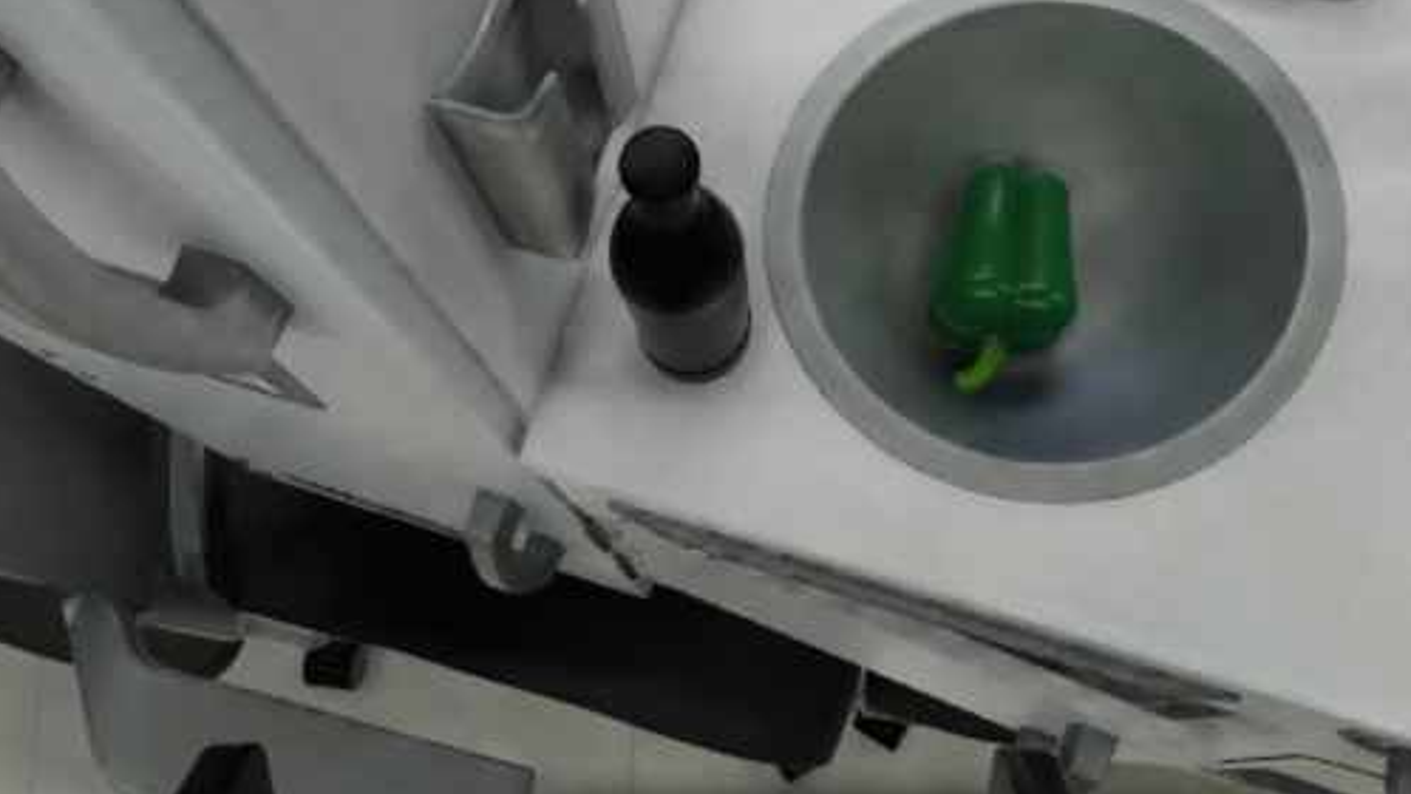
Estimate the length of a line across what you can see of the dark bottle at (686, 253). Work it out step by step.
True size ≈ 3.2 cm
Edge pixels: (609, 259), (744, 249)
Size in the image = √((744 − 609)² + (259 − 249)²) = 135 px
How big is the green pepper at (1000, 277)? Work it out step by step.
True size ≈ 6.5 cm
Edge pixels: (1000, 161), (1000, 368)
Size in the image = 368 − 161 = 207 px
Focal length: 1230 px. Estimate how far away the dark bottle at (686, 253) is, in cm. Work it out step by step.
Distance from the camera = focal length × true size / size in the image = 1230 × 3.2 / 135 = 29.2 cm
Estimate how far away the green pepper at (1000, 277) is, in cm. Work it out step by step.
Distance from the camera = focal length × true size / size in the image = 1230 × 6.5 / 207 = 38.6 cm
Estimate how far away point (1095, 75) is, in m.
0.392
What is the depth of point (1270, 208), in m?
0.368
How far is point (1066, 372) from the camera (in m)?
0.411
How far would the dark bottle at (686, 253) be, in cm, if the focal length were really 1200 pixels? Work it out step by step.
Distance from the camera = focal length × true size / size in the image = 1200 × 3.2 / 135 = 28.4 cm
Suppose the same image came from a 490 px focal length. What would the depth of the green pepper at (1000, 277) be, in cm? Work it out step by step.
Distance from the camera = focal length × true size / size in the image = 490 × 6.5 / 207 = 15.4 cm
